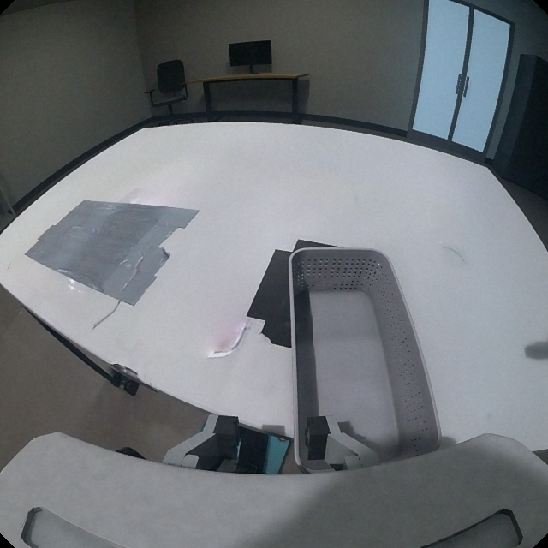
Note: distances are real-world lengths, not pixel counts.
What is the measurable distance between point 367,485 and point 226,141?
0.657 meters

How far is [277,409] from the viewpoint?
0.582ft

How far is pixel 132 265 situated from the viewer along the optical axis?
286mm

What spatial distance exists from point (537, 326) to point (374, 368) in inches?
9.73

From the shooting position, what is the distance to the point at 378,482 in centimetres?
5.9

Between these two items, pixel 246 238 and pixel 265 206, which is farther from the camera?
pixel 265 206

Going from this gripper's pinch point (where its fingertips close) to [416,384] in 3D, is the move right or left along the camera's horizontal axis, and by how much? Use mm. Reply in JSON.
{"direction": "right", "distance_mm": 96}

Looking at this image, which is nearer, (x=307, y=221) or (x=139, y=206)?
(x=307, y=221)

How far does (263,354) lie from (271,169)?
1.129ft

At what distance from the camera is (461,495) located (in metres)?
0.044

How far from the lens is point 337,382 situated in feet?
0.617

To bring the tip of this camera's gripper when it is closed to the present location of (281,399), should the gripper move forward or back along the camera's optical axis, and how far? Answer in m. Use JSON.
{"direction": "forward", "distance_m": 0.063}

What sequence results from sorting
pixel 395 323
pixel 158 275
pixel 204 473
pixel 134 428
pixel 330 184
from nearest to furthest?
pixel 204 473, pixel 395 323, pixel 158 275, pixel 330 184, pixel 134 428

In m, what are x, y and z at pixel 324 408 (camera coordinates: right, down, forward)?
(0.038, 0.101, 0.174)

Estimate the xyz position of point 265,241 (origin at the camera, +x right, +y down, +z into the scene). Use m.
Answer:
(-0.010, -0.039, 0.307)

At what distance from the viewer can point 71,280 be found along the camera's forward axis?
27.1cm

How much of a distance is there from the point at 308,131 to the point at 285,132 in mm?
63

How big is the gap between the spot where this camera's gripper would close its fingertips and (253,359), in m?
0.089

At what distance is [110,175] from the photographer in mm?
495

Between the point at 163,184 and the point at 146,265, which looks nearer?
the point at 146,265

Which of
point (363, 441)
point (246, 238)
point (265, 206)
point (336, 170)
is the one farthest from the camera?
point (336, 170)

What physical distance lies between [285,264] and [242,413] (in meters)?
0.159

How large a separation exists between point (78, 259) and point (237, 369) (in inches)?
11.20

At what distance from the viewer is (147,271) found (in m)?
0.277

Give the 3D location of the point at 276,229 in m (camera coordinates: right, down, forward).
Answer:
(0.003, -0.055, 0.321)

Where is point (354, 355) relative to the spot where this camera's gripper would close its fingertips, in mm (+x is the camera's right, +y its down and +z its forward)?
(68, -11, 83)

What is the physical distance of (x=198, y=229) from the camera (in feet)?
1.071
